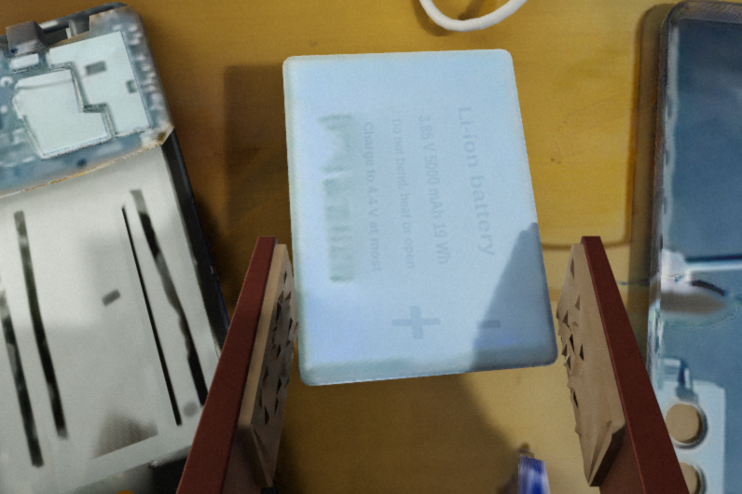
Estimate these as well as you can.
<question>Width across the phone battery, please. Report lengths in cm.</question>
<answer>Somewhere near 5.4 centimetres.</answer>
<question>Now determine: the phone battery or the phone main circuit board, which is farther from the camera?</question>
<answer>That would be the phone main circuit board.</answer>
